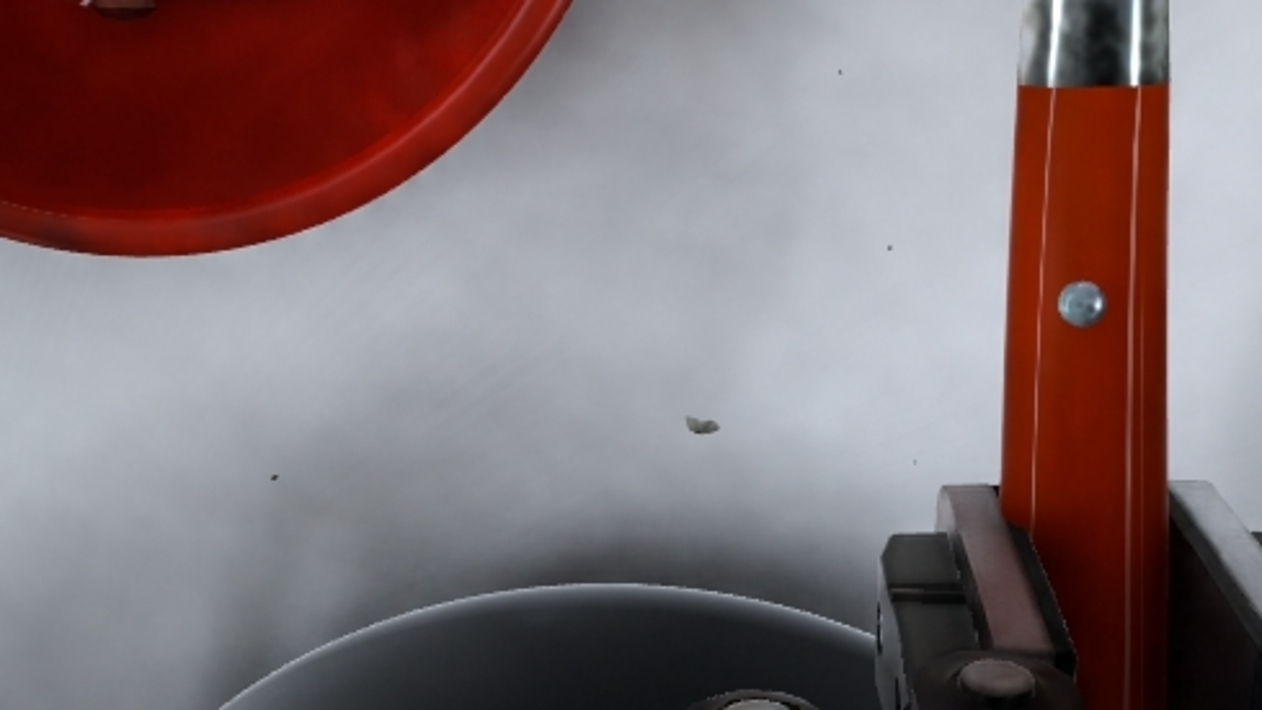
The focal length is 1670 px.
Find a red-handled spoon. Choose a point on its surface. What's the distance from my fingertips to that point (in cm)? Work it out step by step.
Where the fingertips would meet: at (1058, 570), depth: about 16.8 cm
Red-handled spoon: at (1059, 427), depth: about 14.8 cm
Ahead = object depth - fingertip depth = 14.8 - 16.8 = -2.0 cm
Right of the fingertips: about -0.4 cm
Down from the fingertips: about -1.6 cm
Straight-line distance = sqrt(ahead^2 + right^2 + down^2) = sqrt((-2.0)^2 + (-0.4)^2 + (-1.6)^2) = 2.6 cm
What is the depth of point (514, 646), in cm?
28.4
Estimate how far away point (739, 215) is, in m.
0.303
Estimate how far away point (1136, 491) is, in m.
0.148
